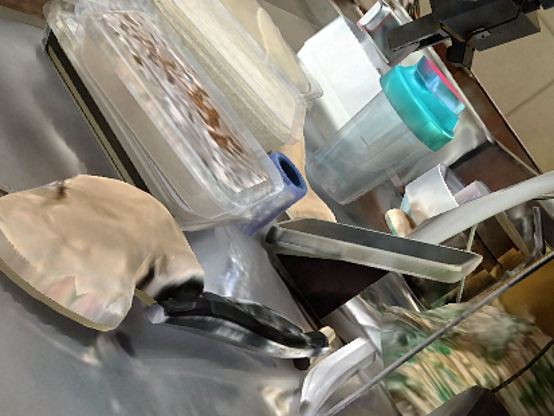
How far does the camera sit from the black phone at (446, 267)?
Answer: 591mm
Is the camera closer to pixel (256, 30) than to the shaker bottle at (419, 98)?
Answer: No
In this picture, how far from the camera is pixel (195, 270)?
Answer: 446mm
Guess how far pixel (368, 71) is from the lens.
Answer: 962mm
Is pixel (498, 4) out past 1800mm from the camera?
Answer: No
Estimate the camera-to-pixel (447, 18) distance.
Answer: 887mm
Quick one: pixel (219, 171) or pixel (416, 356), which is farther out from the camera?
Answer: Pixel (416, 356)
